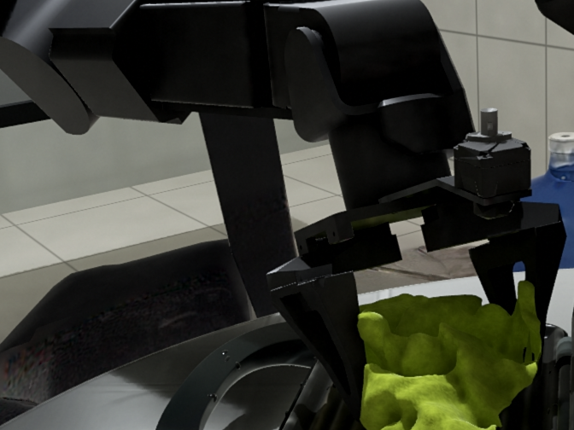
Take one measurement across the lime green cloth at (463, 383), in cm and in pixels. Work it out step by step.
Physical span: about 8.4 cm
Opposite edges: (363, 386), (532, 382)
Span in pixels = sqrt((532 - 363)^2 + (386 - 382)^2) = 169 px
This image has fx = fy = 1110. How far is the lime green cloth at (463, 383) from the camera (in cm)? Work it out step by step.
Depth = focal length * physical span / span in pixels = 1110 * 8.4 / 169 = 55.2 cm
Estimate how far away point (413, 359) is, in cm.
53.0
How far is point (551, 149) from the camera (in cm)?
205.0
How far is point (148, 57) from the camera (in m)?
0.708
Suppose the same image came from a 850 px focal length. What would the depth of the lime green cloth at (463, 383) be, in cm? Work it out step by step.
Depth = focal length * physical span / span in pixels = 850 * 8.4 / 169 = 42.2 cm
